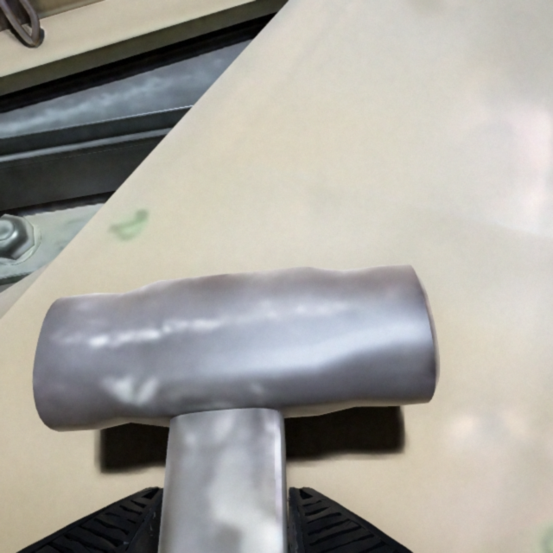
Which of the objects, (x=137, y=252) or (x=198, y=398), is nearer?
(x=198, y=398)

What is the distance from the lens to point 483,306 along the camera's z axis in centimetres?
15.9

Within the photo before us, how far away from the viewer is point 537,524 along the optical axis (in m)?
0.130

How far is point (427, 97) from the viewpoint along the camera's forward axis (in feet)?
0.664

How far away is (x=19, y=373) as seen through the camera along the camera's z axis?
16.1 cm

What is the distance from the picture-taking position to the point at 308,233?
17.7 centimetres

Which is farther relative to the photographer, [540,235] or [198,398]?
[540,235]

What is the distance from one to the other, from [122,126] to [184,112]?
0.121ft

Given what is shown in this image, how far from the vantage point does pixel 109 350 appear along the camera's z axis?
4.22 inches

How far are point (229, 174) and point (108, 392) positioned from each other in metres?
0.112

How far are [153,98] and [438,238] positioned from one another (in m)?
0.185

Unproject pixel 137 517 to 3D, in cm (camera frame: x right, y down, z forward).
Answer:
(-2.8, 4.8, 9.4)

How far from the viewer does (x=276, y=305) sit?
10.8 cm

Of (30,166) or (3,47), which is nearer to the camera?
(3,47)

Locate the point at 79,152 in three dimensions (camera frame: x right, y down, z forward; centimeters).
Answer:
(-11.6, -7.3, 27.6)

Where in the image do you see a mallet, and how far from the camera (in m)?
[229, 395], 0.101 m

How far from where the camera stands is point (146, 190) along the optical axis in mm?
192

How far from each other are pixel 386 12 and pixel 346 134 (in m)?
0.080
